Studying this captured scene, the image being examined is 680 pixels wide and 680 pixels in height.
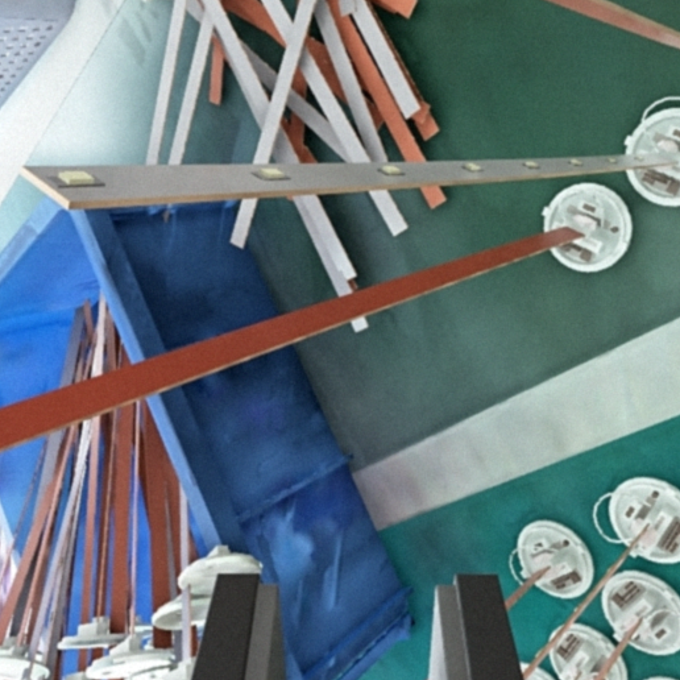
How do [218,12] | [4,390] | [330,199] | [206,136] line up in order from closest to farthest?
[218,12] < [330,199] < [206,136] < [4,390]

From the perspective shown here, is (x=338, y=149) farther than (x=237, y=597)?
Yes

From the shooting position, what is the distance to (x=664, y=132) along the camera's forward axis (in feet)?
0.98

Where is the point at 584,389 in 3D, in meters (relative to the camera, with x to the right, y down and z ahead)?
(0.122, 0.024, 0.354)

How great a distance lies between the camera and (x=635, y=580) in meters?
0.36

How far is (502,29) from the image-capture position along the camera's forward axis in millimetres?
335

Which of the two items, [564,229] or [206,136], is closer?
[564,229]

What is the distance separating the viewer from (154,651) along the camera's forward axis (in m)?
0.37

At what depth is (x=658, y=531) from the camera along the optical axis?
33.5 cm

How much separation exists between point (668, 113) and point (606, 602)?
24.2cm

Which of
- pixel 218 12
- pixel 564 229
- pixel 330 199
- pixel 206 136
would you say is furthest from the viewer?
pixel 206 136

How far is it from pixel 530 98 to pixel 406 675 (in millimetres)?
371

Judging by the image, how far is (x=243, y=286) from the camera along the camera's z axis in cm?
47.0

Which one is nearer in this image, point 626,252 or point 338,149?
point 626,252

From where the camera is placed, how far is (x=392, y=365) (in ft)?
1.41

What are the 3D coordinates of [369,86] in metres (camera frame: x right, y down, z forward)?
(0.016, -0.138, 0.374)

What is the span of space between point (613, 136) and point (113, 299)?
0.895 feet

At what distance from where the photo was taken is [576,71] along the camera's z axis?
12.51 inches

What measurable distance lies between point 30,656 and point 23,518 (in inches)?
5.29

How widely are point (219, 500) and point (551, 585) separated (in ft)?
0.60

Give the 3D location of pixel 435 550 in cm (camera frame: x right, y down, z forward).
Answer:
(5.8, 12.7, 44.2)

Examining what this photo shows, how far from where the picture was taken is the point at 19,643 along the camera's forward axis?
46.7cm

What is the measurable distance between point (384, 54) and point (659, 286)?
18.1cm
